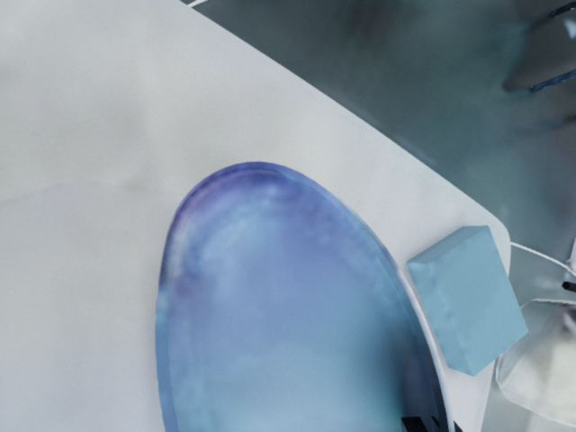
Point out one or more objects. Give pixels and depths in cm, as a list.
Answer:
- light blue block [466, 296]: 46.8 cm

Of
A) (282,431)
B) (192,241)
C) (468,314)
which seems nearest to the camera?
(282,431)

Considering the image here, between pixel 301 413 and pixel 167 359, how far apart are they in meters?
0.140

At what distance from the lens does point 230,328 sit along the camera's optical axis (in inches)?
11.99

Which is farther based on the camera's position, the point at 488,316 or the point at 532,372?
the point at 532,372

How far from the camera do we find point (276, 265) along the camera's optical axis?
262mm

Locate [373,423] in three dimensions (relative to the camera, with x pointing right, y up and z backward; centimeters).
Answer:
(4.0, -9.8, -20.8)

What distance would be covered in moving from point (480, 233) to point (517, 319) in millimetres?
111

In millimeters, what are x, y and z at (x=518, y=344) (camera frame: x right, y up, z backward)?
(779, -433, -1484)

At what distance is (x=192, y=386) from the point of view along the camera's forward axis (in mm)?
338

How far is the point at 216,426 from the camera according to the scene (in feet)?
1.049

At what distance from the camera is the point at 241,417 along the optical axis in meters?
0.295

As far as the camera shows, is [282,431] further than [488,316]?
No

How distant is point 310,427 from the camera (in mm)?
242

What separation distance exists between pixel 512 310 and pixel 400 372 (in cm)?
36.3

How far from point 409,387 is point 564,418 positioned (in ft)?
4.771

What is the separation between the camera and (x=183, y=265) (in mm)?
328

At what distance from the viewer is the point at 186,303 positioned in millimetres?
338
